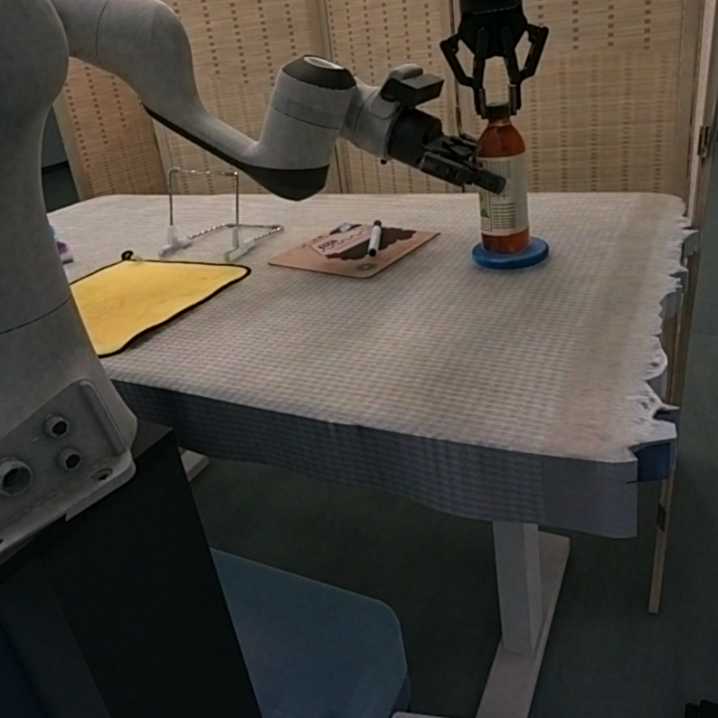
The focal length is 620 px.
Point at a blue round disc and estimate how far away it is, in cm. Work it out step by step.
Location: (500, 260)
Opposite edges: (472, 259), (548, 249)
Apparent span = sqrt((548 - 472)**2 + (259 - 249)**2) = 77 px
True span ~ 10.3 cm
Depth = focal length * true span / apparent span = 620 * 10.3 / 77 = 82.9 cm
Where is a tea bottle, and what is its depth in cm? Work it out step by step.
Location: (500, 135)
Opposite edges: (499, 119), (505, 253)
Apparent span = sqrt((505 - 499)**2 + (253 - 119)**2) = 134 px
True span ~ 17.4 cm
Depth = focal length * true span / apparent span = 620 * 17.4 / 134 = 80.5 cm
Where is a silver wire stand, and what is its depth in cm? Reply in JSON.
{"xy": [240, 246], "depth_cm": 101.3}
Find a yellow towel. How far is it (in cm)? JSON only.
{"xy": [129, 294], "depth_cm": 90.0}
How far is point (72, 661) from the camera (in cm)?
51.8
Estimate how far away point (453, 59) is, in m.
0.762
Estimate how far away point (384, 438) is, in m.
0.543
